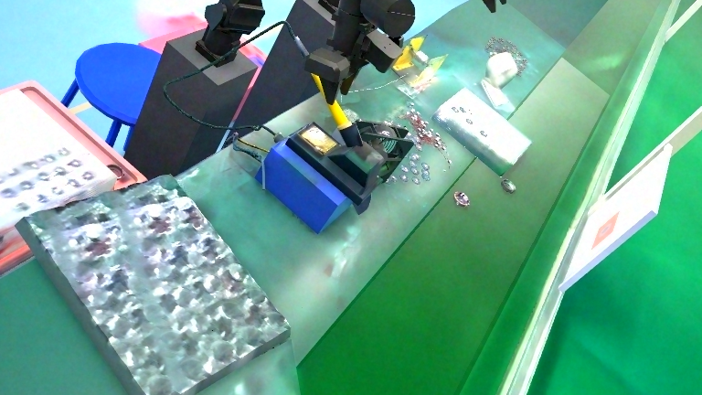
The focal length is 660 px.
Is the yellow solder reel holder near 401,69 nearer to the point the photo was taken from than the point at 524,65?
yes
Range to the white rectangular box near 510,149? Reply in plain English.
As far as I can tell, the white rectangular box near 510,149 is 1.62 m from the camera.
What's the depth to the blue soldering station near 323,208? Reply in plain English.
The blue soldering station near 323,208 has a depth from the camera of 1.12 m.
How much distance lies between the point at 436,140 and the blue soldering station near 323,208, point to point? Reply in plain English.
The blue soldering station near 323,208 lies at a distance from the point at 436,140 of about 0.52 m.
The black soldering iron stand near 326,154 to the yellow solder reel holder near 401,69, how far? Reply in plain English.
The black soldering iron stand near 326,154 and the yellow solder reel holder near 401,69 sit about 0.64 m from each other.
